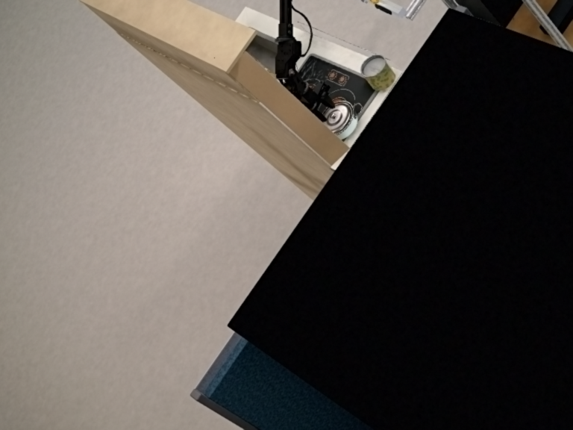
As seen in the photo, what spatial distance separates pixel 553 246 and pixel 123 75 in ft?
8.381

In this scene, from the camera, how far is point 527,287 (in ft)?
9.763

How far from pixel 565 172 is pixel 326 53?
0.863m

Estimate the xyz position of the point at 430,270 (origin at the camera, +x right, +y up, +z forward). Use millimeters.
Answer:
(278, -107, 2771)

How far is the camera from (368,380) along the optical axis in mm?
2773

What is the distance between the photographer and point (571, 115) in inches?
112.78

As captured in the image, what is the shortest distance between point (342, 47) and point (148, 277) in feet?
4.422

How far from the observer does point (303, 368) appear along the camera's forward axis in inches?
111.69

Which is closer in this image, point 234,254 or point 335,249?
point 335,249

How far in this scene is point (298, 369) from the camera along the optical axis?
284.3 cm

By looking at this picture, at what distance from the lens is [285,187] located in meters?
4.432

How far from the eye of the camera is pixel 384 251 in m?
2.858

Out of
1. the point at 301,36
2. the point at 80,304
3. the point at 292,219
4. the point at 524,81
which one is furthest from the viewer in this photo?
the point at 80,304

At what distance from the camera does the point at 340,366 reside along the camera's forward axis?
2.784m

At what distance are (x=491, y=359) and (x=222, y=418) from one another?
1326 mm

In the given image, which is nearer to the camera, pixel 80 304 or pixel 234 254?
pixel 234 254

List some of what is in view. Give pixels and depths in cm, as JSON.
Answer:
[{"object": "silver metal pot", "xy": [353, 123], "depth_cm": 336.9}, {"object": "tin can", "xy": [378, 76], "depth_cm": 335.2}]

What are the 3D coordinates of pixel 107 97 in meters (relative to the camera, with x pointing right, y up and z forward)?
(-0.647, 0.424, 5.184)
